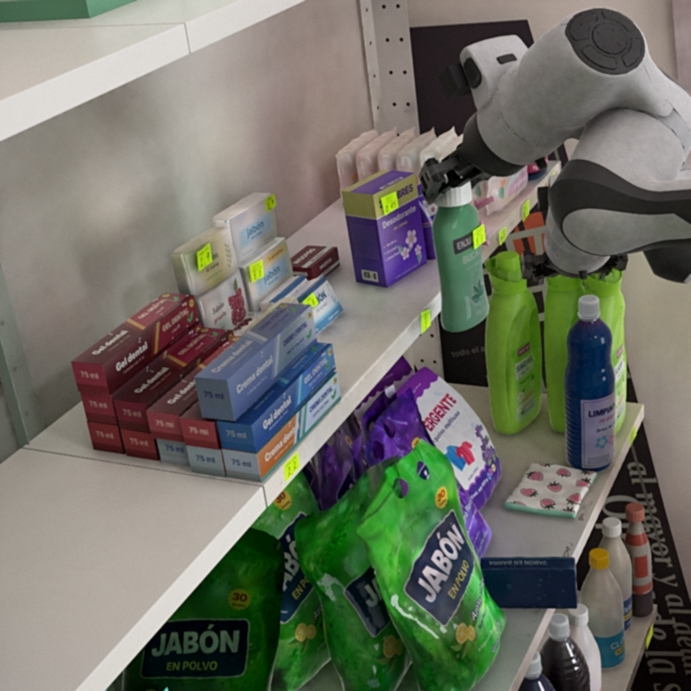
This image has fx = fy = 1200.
From the look of it, the green mouthwash bottle at (455, 278) is 1.35 m from the camera.
From the camera's viewpoint, the farther of pixel (484, 324) and the green detergent bag at (459, 604) is pixel (484, 324).
Comparing pixel (33, 526) with the blue liquid bottle at (587, 368), the object at greater depth is the blue liquid bottle at (587, 368).
Of the two, pixel (545, 627) and the white strawberry print cloth at (550, 484), the one nearest the camera is pixel (545, 627).
distance from the white strawberry print cloth at (550, 484) to pixel (654, 235) is roughly 0.82 m
Looking at pixel (372, 158) and pixel (654, 235), the one further back is pixel (372, 158).
